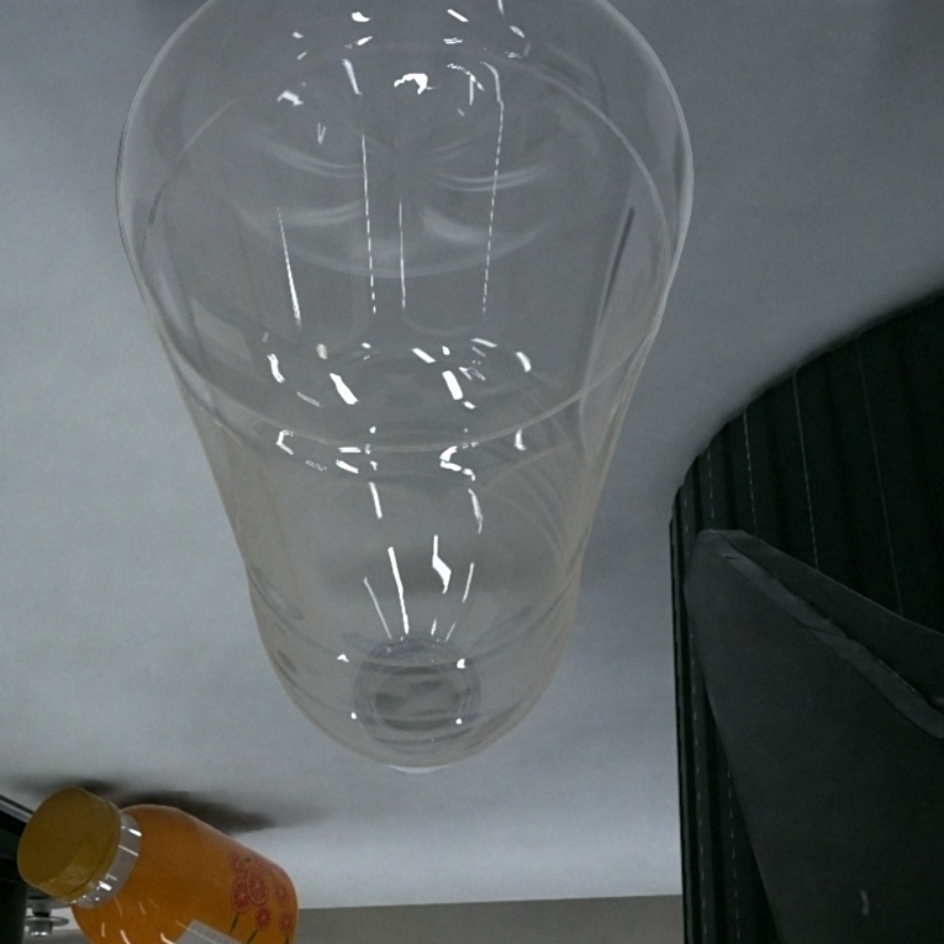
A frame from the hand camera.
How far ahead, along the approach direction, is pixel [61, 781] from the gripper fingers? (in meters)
around 0.127 meters
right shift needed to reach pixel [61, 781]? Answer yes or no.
no
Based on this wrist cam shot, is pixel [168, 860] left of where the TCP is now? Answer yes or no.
yes
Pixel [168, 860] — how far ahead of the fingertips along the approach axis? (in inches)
around 4.0 inches
